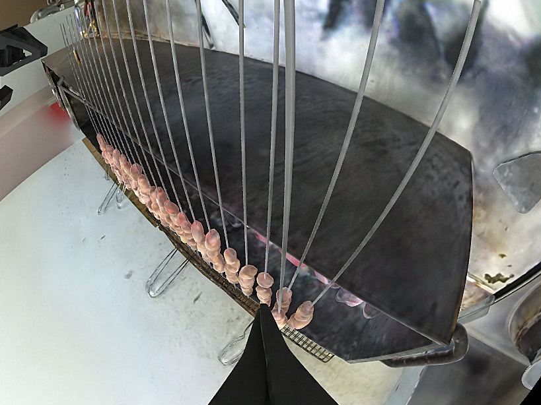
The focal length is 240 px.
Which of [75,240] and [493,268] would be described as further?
[75,240]

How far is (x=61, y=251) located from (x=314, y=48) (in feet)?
3.318

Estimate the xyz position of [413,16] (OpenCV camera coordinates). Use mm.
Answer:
(171, -207, 179)

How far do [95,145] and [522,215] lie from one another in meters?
0.875

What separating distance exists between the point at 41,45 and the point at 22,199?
112.5cm

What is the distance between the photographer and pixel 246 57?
358 mm

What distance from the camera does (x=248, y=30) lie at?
32.0 cm

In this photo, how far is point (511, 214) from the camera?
0.229 meters

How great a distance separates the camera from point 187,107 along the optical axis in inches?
9.77

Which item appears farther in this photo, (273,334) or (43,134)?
(43,134)

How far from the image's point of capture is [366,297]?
5.16 inches

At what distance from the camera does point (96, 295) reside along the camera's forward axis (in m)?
0.575

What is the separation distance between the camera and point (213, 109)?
247 mm

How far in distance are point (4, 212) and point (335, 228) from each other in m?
1.524

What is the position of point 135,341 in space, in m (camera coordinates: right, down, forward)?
(-0.369, 0.402, 0.516)

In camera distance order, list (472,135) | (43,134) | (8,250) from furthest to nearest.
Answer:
(43,134) > (8,250) > (472,135)

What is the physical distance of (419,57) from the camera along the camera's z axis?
21.0 cm
